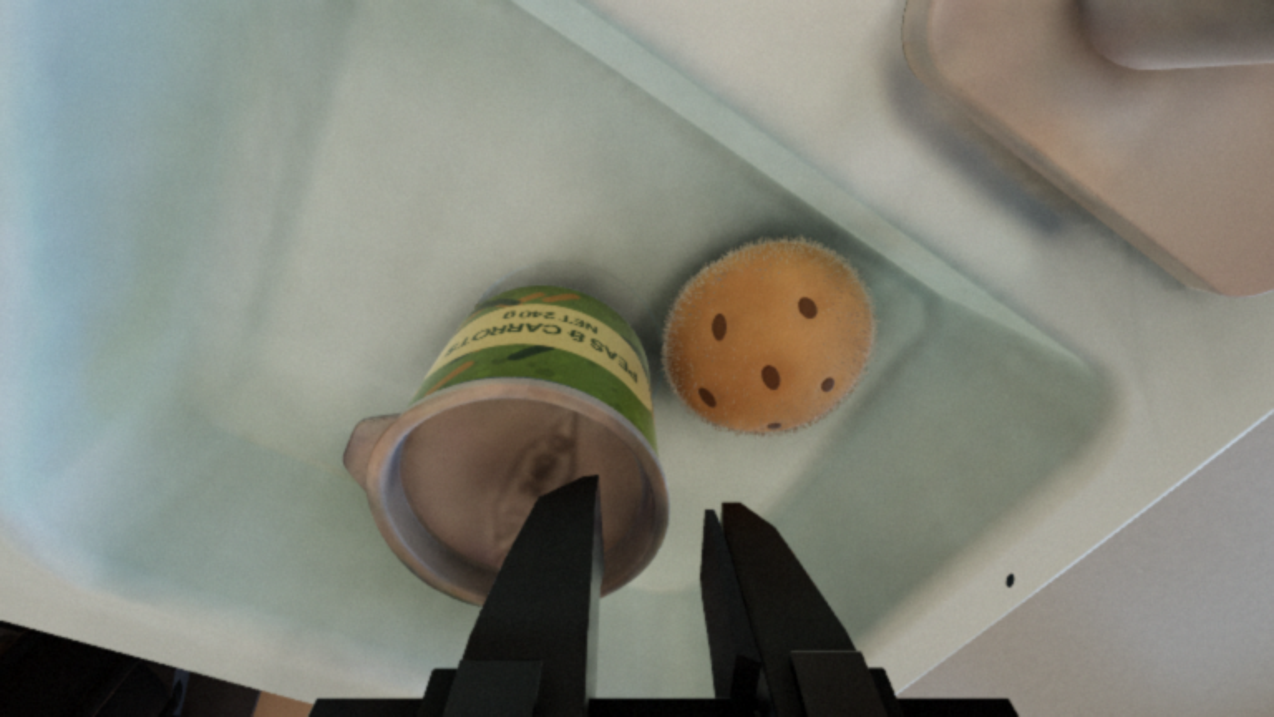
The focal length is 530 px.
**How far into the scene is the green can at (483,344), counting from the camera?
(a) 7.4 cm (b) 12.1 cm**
b

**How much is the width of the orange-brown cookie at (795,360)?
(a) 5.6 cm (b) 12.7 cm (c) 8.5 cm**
a

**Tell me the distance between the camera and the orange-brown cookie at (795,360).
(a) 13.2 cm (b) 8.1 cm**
a

